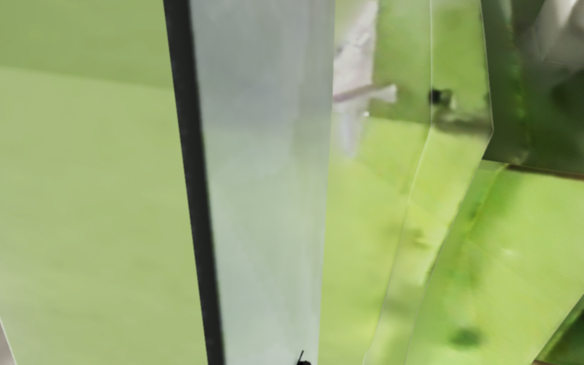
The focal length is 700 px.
the spot at pixel (46,349) depth estimate: 58 in.
the spot at pixel (124,209) depth estimate: 46 in.
the spot at pixel (359,226) depth estimate: 45 in.
the spot at pixel (496,302) depth estimate: 54 in.
the spot at pixel (521,204) depth estimate: 46 in.
the spot at pixel (408,12) depth estimate: 47 in.
camera range to the spot at pixel (124,259): 49 in.
Euclidean the spot at pixel (124,259)–the spot at pixel (408,12): 26 in.
